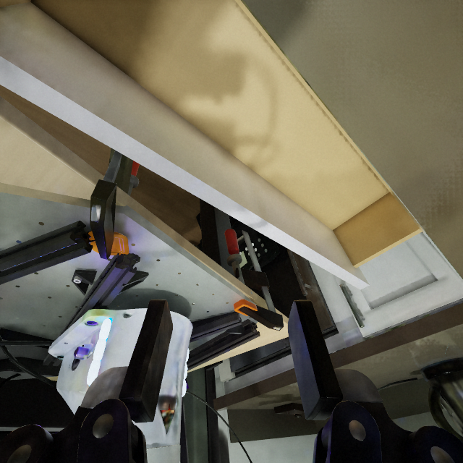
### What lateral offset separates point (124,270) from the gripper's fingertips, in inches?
5.0 inches to the left

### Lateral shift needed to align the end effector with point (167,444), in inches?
2.7 inches to the left

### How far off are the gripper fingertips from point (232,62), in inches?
about 11.0 inches

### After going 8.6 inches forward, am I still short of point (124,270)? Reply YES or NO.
NO

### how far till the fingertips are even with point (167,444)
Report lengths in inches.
about 0.4 inches

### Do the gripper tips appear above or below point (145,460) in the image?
above

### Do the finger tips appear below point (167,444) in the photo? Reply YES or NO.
NO

